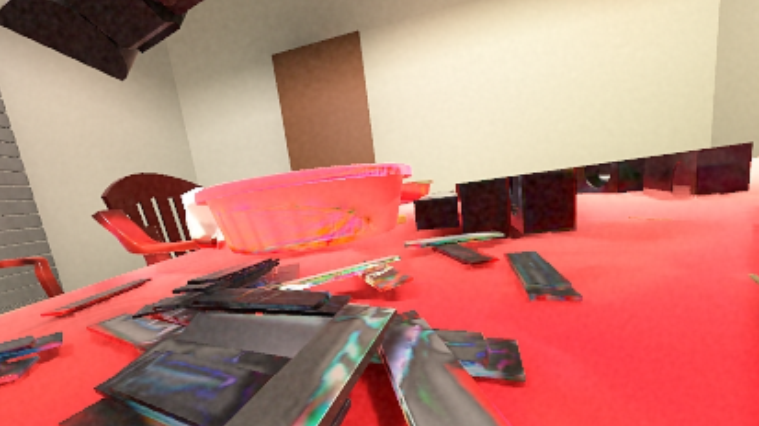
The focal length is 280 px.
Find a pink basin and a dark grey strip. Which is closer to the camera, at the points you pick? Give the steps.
Pink basin: pixel (272, 202), depth ≈ 16.2 cm
Dark grey strip: pixel (543, 285), depth ≈ 6.6 cm
Depths: 6.6 < 16.2
Answer: dark grey strip
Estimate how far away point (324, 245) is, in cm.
17.5
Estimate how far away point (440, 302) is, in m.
0.071
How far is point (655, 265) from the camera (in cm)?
7.5
